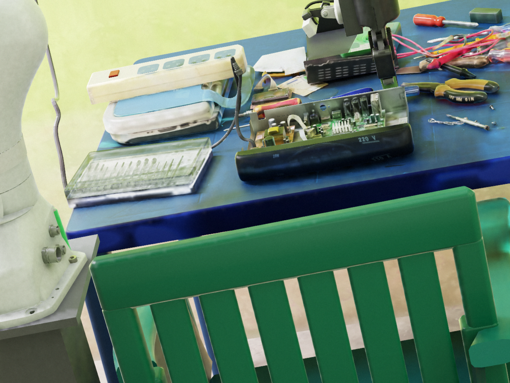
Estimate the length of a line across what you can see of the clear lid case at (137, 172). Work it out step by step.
Real size ≈ 21.3 cm
Endpoints: (69, 181), (209, 163)
Size in pixels = √((209 − 69)² + (181 − 163)²) = 141 px
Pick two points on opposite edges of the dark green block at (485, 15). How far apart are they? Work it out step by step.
Real size ≈ 5.7 cm
Endpoints: (469, 15), (502, 16)
Size in pixels = √((502 − 469)² + (16 − 15)²) = 33 px
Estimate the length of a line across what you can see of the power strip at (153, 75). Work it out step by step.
Real size ≈ 27.0 cm
Endpoints: (86, 89), (246, 58)
Size in pixels = √((246 − 86)² + (89 − 58)²) = 163 px
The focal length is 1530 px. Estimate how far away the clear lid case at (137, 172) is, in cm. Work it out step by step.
Depth = focal length × real size ÷ size in pixels = 1530 × 21.3 ÷ 141 = 231.1 cm
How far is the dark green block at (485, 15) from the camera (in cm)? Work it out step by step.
Depth = focal length × real size ÷ size in pixels = 1530 × 5.7 ÷ 33 = 264.3 cm
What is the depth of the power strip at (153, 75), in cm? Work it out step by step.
Depth = focal length × real size ÷ size in pixels = 1530 × 27.0 ÷ 163 = 253.4 cm
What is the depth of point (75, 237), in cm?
222.0
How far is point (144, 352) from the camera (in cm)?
178.5
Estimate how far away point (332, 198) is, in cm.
216.4
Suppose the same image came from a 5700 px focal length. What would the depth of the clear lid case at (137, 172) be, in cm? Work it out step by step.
Depth = focal length × real size ÷ size in pixels = 5700 × 21.3 ÷ 141 = 861.1 cm
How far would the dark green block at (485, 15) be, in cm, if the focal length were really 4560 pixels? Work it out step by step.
Depth = focal length × real size ÷ size in pixels = 4560 × 5.7 ÷ 33 = 787.6 cm
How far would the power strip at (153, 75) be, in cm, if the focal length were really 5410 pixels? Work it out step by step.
Depth = focal length × real size ÷ size in pixels = 5410 × 27.0 ÷ 163 = 896.1 cm
